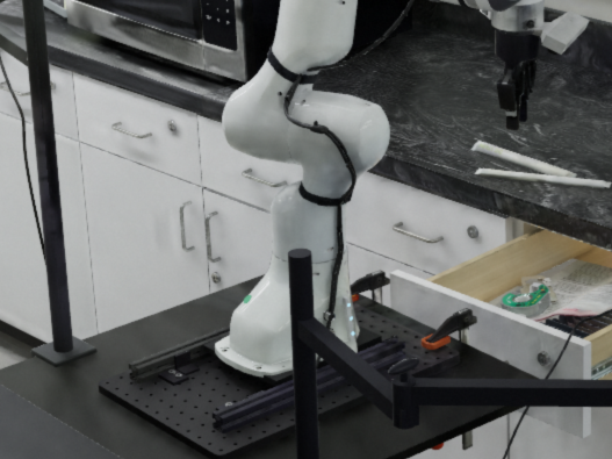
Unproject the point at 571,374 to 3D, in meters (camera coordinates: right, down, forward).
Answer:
(0.403, 0.220, 3.100)

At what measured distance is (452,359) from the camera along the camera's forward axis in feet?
10.09

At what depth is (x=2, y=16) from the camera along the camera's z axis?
15.106ft

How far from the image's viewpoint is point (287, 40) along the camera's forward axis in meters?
2.92

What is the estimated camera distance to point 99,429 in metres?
2.94

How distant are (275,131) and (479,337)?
533 mm

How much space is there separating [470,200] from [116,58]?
104.0 cm

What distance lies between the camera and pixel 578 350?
10.081ft

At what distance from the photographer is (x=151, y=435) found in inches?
114.79

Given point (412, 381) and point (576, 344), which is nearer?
point (412, 381)

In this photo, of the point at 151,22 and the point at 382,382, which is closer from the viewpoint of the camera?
the point at 382,382

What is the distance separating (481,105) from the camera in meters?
3.91

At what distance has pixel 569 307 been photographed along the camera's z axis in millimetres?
3324

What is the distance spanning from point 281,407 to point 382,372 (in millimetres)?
183

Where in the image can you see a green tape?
(526, 306)

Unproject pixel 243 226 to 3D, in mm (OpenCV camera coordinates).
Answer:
(-125, -7, 4085)

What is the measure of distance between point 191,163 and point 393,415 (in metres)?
1.79

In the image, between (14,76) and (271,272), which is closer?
(271,272)

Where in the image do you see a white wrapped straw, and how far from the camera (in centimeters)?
[486,173], 356.3 centimeters
